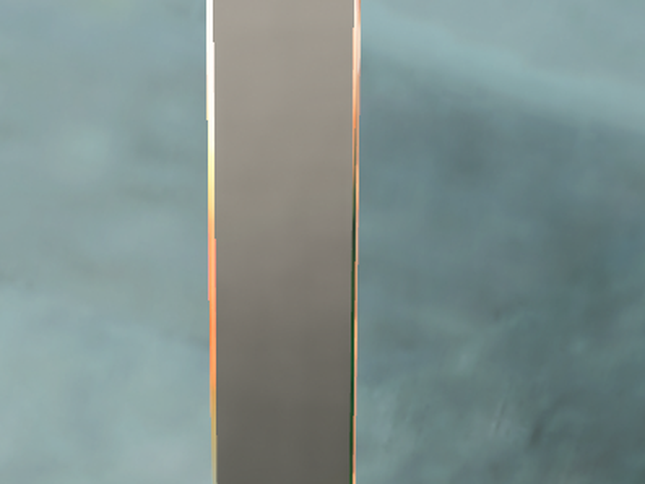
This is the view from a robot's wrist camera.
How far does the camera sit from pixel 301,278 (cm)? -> 11.3 centimetres.
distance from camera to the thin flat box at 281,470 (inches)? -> 4.5 inches.
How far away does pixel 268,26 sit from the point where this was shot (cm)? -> 11.0 centimetres.
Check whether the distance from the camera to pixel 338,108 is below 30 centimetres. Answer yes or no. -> Yes.
